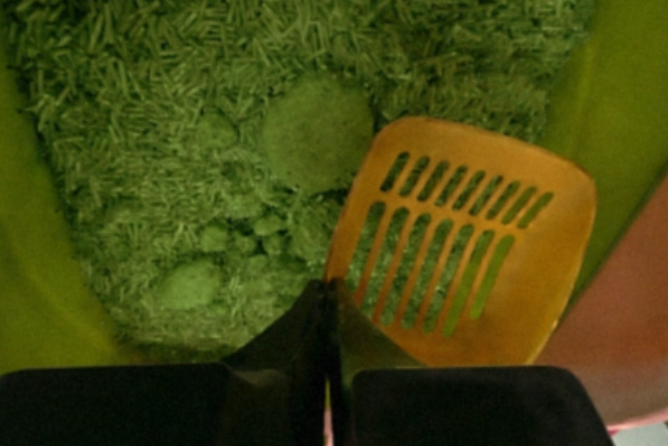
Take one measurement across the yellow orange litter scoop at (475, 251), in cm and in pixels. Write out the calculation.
True size ≈ 10.3 cm
Edge pixels: (345, 203), (571, 288)
Size in the image = √((571 - 345)² + (288 - 203)²) = 241 px
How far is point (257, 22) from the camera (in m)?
0.141
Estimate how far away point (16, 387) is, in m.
0.031
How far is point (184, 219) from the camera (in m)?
0.191
